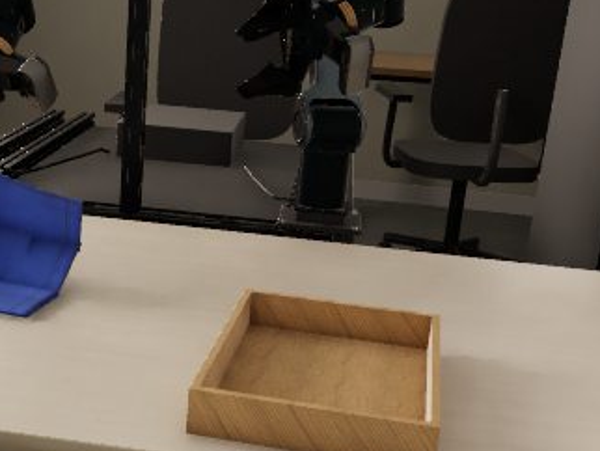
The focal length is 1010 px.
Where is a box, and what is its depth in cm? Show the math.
Pixel: (371, 381)
Edges: (205, 358), (439, 395)
Span in the image = √((439 − 205)² + (395 − 358)²) = 237 px
Physical span ≈ 21.3 cm
Depth = focal length × physical span ÷ span in the image = 1010 × 21.3 ÷ 237 = 90.8 cm
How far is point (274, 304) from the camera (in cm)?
111.6
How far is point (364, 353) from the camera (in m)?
1.073
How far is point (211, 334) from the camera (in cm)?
110.6
